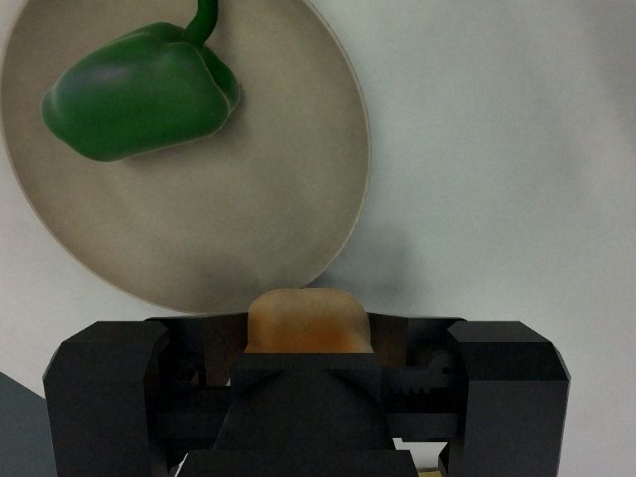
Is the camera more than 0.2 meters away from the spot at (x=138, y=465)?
No.
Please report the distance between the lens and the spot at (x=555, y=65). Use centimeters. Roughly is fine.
In camera coordinates, the spot at (x=555, y=65) has a depth of 20 centimeters.
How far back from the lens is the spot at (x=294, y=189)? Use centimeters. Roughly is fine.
The estimated depth of the spot at (x=294, y=189) from the camera is 22 centimeters.
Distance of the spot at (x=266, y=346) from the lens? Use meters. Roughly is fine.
The estimated depth of the spot at (x=266, y=346) from the camera is 0.18 meters.
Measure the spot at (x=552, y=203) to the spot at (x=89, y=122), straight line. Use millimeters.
The actual distance between the spot at (x=552, y=203) and the spot at (x=89, y=122) is close to 298 millimeters.
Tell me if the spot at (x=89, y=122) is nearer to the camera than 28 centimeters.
Yes.
